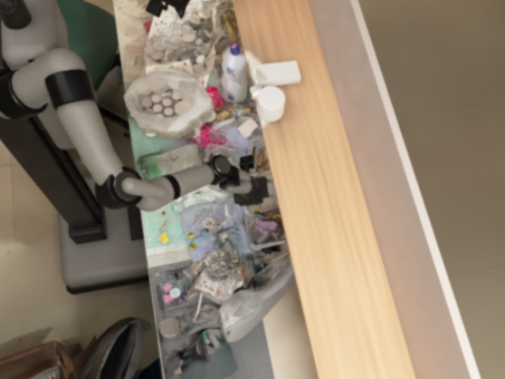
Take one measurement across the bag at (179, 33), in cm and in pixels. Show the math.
Physical size ≈ 23.0 cm
Opposite edges: (151, 26), (215, 42)
Apparent size = √((215 − 151)² + (42 − 26)²) = 66 px
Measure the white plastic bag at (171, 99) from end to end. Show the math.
Physical size ≈ 23.9 cm
Opposite edges: (136, 122), (199, 82)
Apparent size = √((199 − 136)² + (122 − 82)²) = 75 px
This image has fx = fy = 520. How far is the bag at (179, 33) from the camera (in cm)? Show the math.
Distance = focal length × physical size / apparent size = 520 × 23.0 / 66 = 181.2 cm
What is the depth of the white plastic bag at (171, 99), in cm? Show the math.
Distance = focal length × physical size / apparent size = 520 × 23.9 / 75 = 165.7 cm
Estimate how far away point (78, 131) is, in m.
1.060
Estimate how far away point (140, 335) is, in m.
1.722
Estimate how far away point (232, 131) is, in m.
1.735
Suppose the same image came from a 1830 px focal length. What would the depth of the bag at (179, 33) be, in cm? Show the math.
Distance = focal length × physical size / apparent size = 1830 × 23.0 / 66 = 637.7 cm
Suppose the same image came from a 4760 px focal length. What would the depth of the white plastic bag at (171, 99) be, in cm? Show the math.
Distance = focal length × physical size / apparent size = 4760 × 23.9 / 75 = 1516.9 cm
